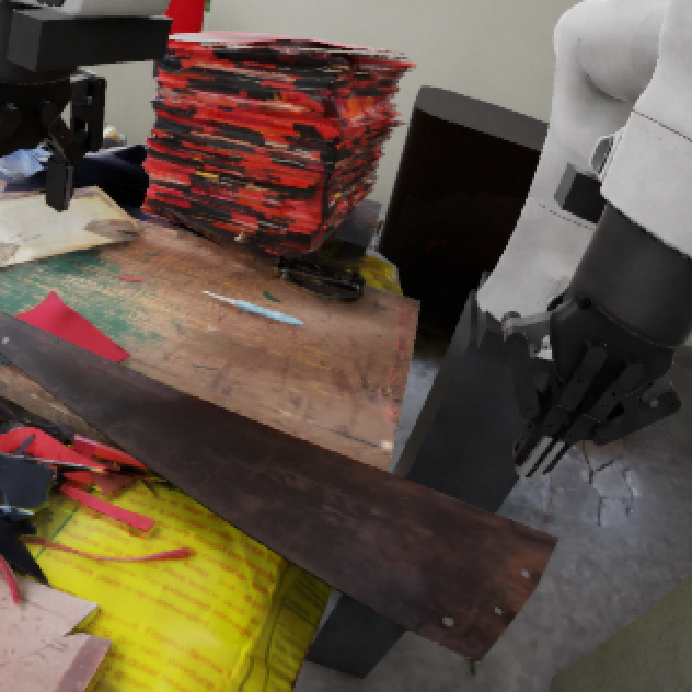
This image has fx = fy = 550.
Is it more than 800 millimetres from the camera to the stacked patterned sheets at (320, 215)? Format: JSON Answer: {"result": false}
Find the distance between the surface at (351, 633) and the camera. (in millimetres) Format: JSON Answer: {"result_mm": 962}
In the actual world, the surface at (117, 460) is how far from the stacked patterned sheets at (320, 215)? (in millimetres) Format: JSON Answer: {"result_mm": 359}
